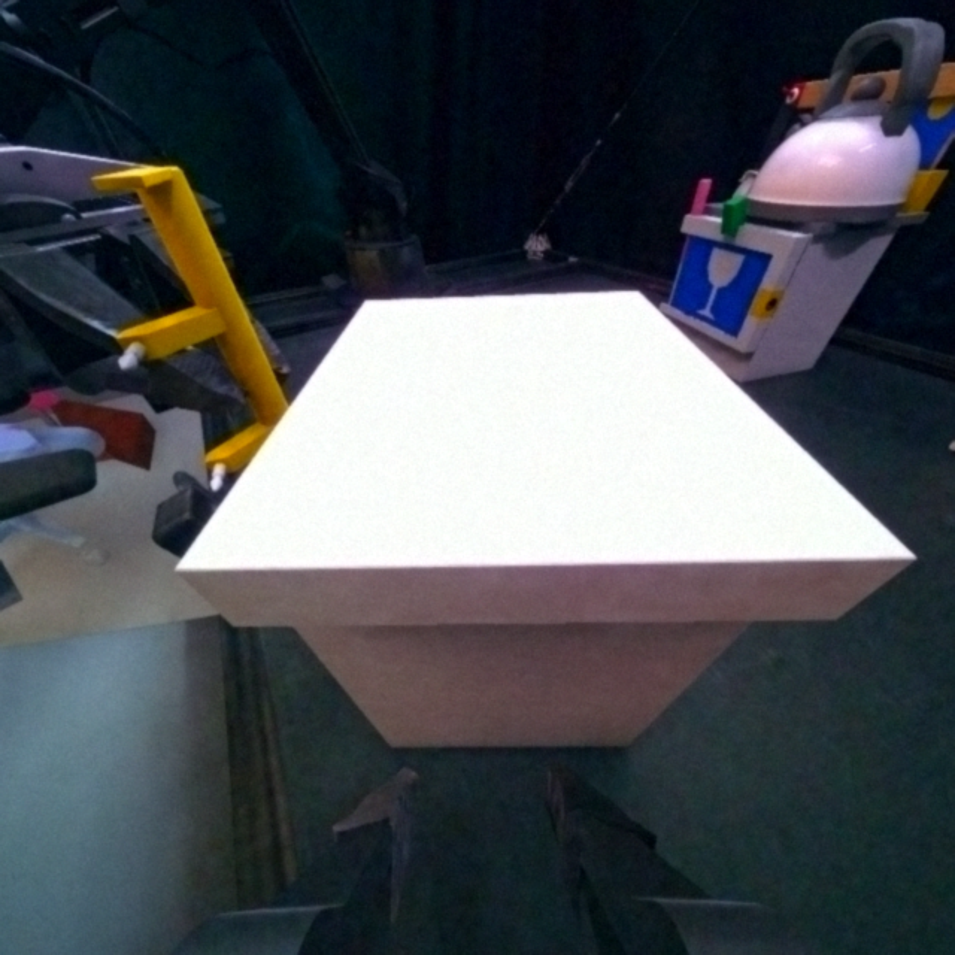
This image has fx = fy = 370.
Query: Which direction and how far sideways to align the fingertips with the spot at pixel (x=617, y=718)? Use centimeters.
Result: For the spot at pixel (x=617, y=718): 5.4 cm to the right.
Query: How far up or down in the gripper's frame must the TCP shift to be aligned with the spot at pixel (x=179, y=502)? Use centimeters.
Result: The up/down move of the end effector in its own frame that lines it up with the spot at pixel (x=179, y=502) is 9.9 cm up.
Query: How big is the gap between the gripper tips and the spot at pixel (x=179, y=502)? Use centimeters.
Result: Around 24.6 cm, I'd say.
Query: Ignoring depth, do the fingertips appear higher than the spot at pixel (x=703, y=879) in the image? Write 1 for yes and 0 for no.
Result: 1.
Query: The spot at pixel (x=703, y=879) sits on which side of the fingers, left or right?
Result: Easy: right.
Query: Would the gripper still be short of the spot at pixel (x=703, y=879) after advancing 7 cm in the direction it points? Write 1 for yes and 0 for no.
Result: 0
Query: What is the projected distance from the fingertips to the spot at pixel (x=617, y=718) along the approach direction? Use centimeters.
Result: That'd be 2.5 cm.
